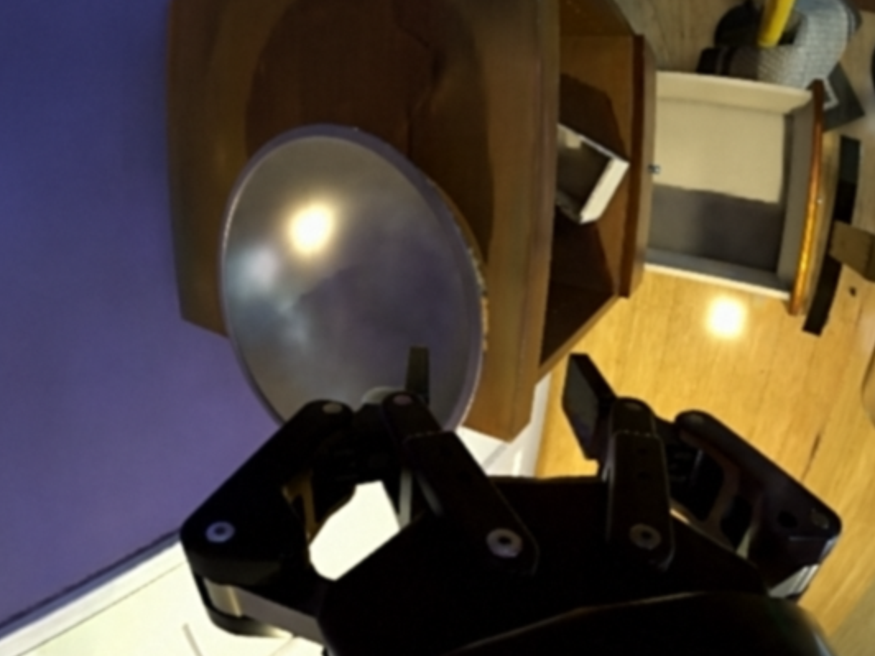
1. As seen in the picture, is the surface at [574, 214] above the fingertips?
yes
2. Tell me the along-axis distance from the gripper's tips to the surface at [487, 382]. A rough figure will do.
approx. 4 in
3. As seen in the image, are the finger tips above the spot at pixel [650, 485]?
yes
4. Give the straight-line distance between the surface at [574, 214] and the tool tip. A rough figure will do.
approx. 16 in
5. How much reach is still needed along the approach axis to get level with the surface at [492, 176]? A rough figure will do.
approx. 5 in
